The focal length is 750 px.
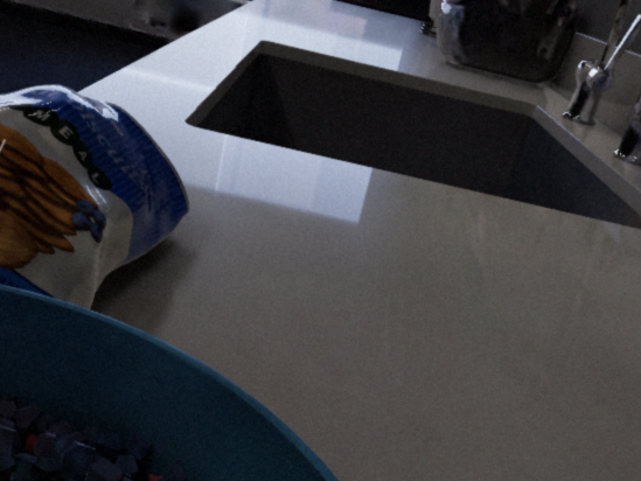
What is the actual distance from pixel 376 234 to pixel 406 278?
0.190 feet

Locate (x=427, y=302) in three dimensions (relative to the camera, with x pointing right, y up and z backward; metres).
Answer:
(0.052, -0.030, -0.362)

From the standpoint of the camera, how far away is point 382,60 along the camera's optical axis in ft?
3.901

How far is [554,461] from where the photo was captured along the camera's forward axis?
26.1 cm

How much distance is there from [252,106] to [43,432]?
3.334 ft

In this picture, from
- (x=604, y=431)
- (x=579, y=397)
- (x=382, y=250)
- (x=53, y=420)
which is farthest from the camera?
(x=382, y=250)

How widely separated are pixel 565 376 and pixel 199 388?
0.735 ft

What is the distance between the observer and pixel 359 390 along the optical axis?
0.903 feet

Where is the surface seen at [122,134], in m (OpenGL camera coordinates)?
(-0.085, 0.045, -0.321)

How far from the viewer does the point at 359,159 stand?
3.797ft

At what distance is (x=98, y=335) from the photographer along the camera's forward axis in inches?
5.91

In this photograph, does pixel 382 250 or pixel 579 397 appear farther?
pixel 382 250

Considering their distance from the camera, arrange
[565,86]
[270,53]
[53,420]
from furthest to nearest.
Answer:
[565,86] → [270,53] → [53,420]

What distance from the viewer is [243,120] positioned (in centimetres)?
109.7

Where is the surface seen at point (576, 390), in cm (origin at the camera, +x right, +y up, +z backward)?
(10.7, -6.3, -31.3)

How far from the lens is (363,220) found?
1.492ft

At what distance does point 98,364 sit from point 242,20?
1179 mm

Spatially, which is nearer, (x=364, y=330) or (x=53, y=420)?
(x=53, y=420)

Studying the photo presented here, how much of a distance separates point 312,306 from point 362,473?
0.361 feet

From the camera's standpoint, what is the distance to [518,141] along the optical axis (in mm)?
1138

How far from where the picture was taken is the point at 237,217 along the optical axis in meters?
0.411

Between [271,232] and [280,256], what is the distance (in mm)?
30

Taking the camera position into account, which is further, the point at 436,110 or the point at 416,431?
the point at 436,110
